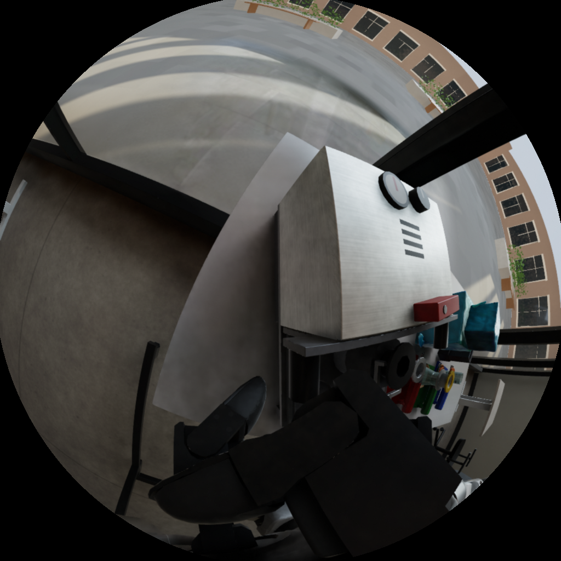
Input: The silver metal box at 350,214 — depth?
Output: roughly 10.7 centimeters
Input: Point 141,383 — depth?
Output: roughly 59.8 centimeters
Input: Point 137,318 — depth?
Output: roughly 74.0 centimeters
Input: Point 359,304 — depth?
Output: roughly 10.1 centimeters
Input: Point 68,246 — depth?
Output: roughly 61.1 centimeters
Input: Point 100,236 — depth?
Output: roughly 69.8 centimeters
Input: Tell me how far into the scene point 340,344 sits, measured from the camera.
Output: roughly 9.5 centimeters
